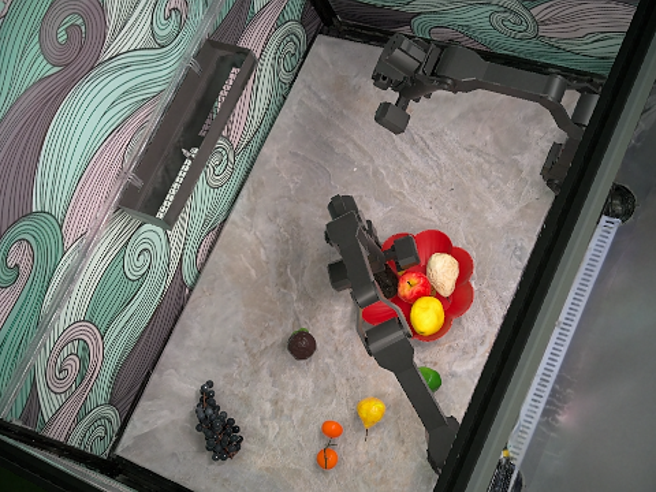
camera-to-pale pear at pixel [439, 265] distance: 2.23 meters
the large yellow lemon at pixel [432, 312] aperture needed: 0.07 meters
the dark purple round fruit at pixel [297, 347] observed depth: 2.30 meters
straight-line distance the large yellow lemon at pixel [432, 312] to the red apple at pixel [412, 286]: 0.07 meters
